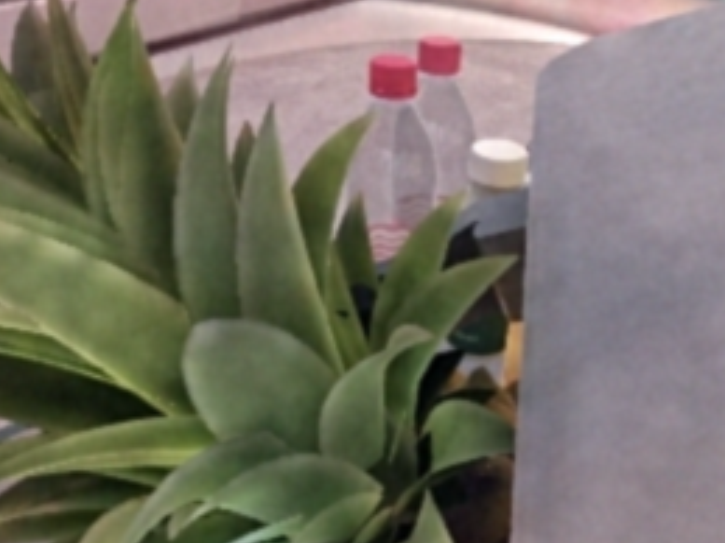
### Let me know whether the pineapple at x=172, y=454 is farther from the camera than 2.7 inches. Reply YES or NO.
YES

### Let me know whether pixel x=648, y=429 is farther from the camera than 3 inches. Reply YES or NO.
NO

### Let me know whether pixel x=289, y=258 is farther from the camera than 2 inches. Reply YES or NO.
YES

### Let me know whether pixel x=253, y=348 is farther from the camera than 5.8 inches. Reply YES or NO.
NO

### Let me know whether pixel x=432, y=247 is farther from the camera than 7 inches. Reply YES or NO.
NO

